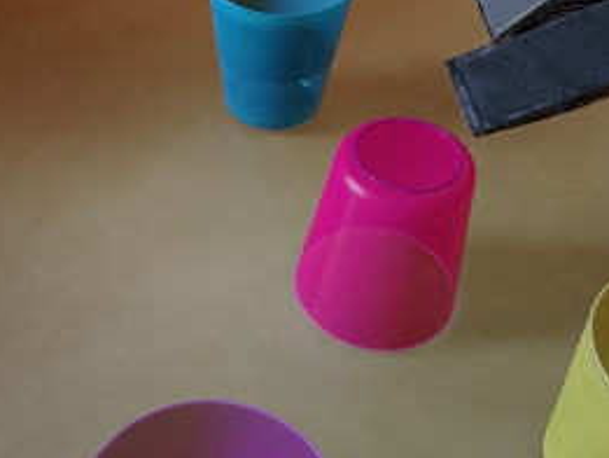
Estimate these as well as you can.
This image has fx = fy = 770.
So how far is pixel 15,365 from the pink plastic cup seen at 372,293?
approx. 162 millimetres
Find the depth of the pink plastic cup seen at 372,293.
approx. 335 millimetres
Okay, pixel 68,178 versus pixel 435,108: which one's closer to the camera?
pixel 68,178
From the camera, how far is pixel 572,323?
approx. 380 millimetres
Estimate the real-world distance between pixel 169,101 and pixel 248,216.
approx. 107 millimetres
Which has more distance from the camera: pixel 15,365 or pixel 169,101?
pixel 169,101
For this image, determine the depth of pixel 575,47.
approx. 255 millimetres
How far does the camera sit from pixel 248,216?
approx. 409 millimetres
